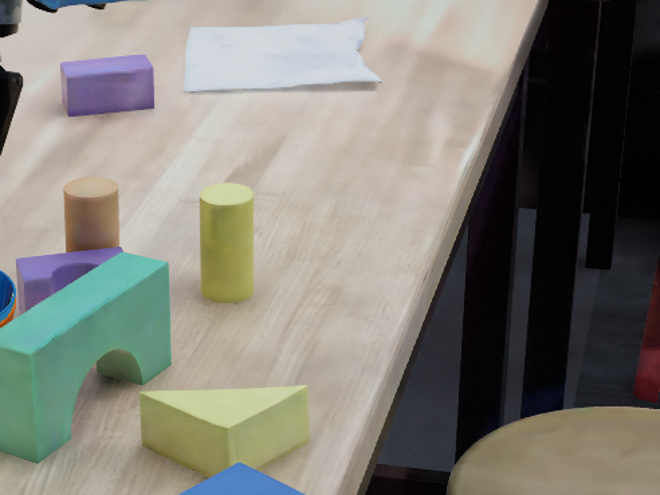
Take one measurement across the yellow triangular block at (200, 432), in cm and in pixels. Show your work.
Actual size ≈ 10.4 cm
Edges: (141, 435), (309, 429)
Apparent size = √((309 − 141)² + (435 − 429)²) = 168 px
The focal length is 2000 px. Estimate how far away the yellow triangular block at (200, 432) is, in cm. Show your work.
Depth = focal length × actual size ÷ apparent size = 2000 × 10.4 ÷ 168 = 123.8 cm
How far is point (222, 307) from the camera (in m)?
1.405
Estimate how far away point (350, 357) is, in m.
1.335
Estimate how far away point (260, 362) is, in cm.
133.2
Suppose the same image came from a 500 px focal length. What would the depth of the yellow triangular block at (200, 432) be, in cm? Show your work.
Depth = focal length × actual size ÷ apparent size = 500 × 10.4 ÷ 168 = 31.0 cm
